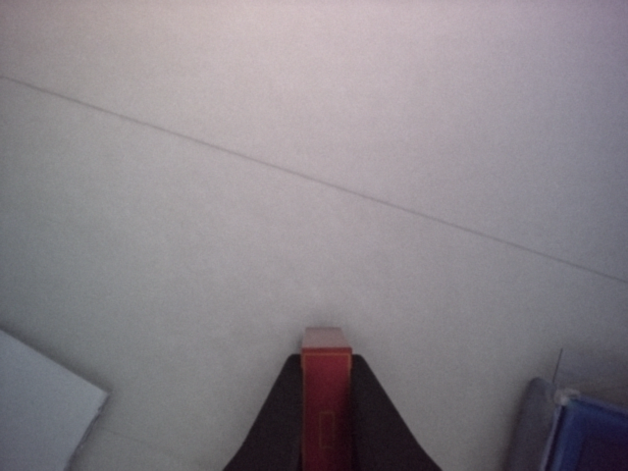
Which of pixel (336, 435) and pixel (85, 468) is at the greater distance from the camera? Checking pixel (336, 435) against pixel (85, 468), the farther from the camera turns out to be pixel (85, 468).
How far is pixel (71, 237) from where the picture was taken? From where the picture was taken, pixel (71, 237) is about 0.138 m away.
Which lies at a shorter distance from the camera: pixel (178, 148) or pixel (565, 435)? Weighing pixel (178, 148) against pixel (565, 435) for camera distance, the nearer is pixel (565, 435).
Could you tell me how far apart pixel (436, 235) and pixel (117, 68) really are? As the crow flies, pixel (436, 235) to pixel (117, 68) is 0.111 m.
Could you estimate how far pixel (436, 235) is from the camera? From where the picture was taken, pixel (436, 235) is about 0.137 m away.
